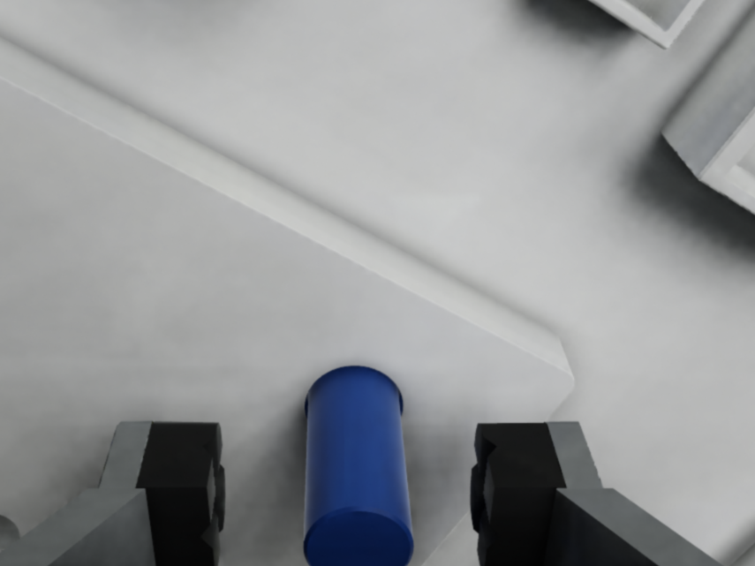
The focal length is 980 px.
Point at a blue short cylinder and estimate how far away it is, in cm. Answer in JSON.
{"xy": [369, 439], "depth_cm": 15.0}
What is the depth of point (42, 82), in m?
0.144
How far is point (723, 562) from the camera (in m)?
0.209
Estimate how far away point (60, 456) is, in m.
0.176
